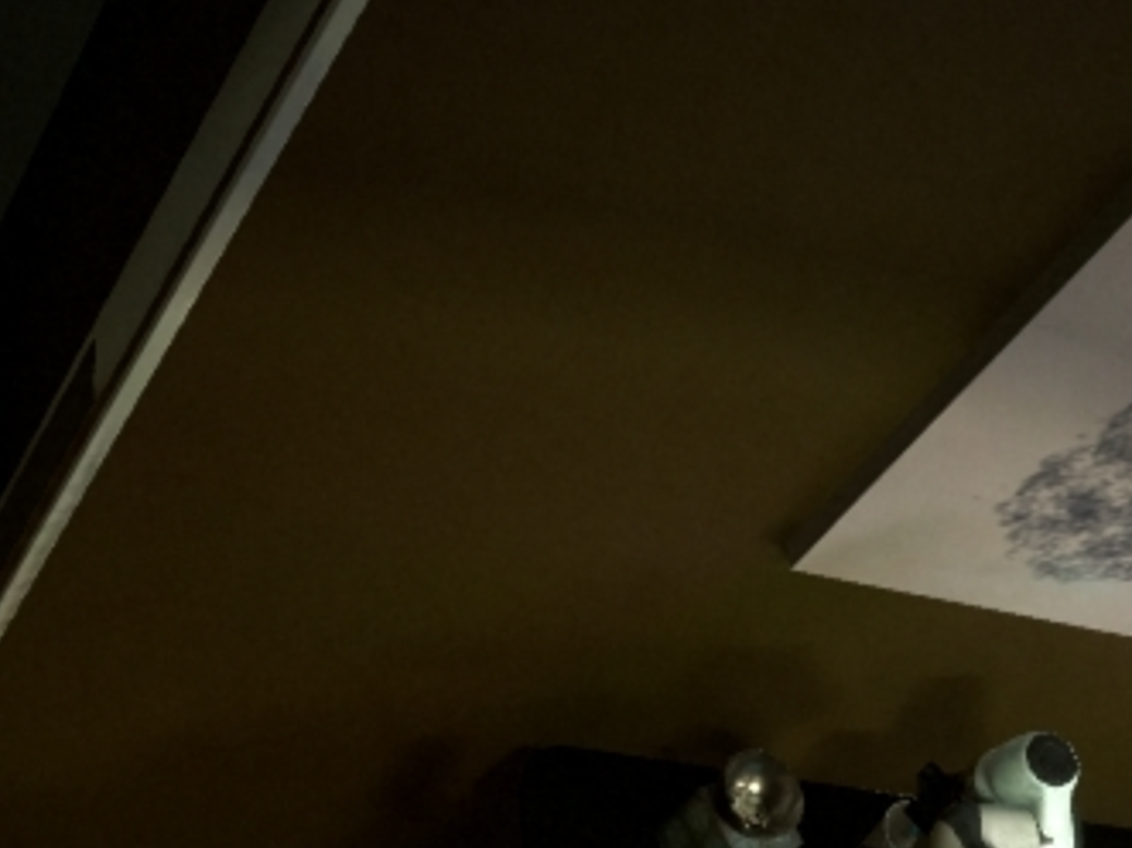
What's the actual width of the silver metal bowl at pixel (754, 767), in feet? 0.4
